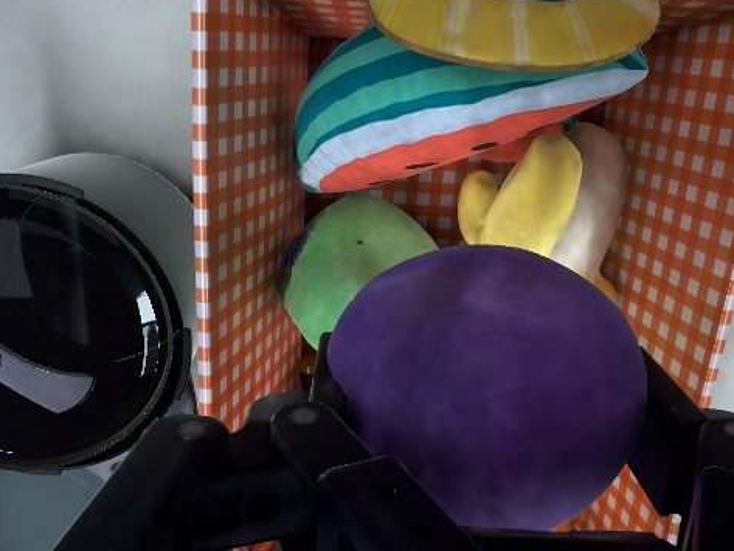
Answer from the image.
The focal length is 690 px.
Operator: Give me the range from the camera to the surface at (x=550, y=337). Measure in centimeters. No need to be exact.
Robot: It's about 12 centimeters away.
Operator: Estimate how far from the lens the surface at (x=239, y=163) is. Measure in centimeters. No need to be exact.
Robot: Approximately 23 centimeters.
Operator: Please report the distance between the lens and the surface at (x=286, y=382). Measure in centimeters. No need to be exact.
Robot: It's 32 centimeters away.
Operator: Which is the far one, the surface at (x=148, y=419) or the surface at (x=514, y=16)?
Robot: The more distant is the surface at (x=148, y=419).
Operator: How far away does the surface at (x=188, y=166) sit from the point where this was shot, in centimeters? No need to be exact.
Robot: 31 centimeters.
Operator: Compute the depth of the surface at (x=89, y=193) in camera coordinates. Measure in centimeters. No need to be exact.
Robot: It's 24 centimeters away.
